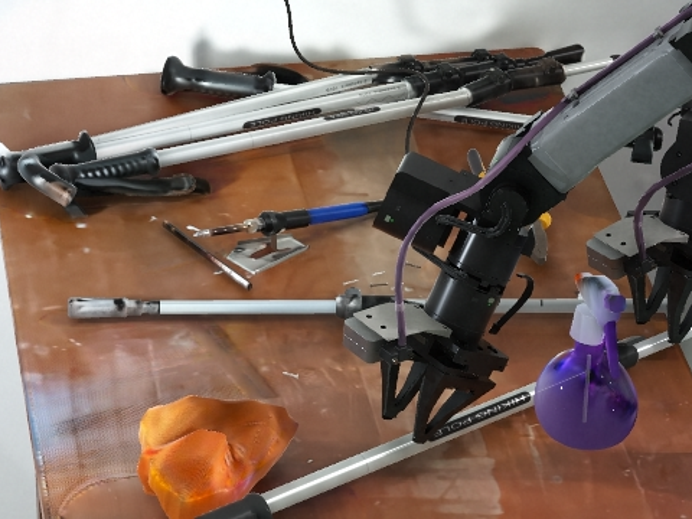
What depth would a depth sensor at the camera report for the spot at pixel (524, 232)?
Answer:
2.90 metres.
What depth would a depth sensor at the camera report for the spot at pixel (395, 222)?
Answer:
2.89 metres.
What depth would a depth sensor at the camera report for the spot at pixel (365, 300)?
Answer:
3.14 metres.
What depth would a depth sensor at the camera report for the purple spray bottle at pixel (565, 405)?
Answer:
2.95 metres.
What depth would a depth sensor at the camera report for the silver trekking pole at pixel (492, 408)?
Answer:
3.00 metres.
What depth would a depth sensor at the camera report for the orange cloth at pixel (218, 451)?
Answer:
2.88 metres.
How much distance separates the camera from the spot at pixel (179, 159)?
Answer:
3.35 metres.
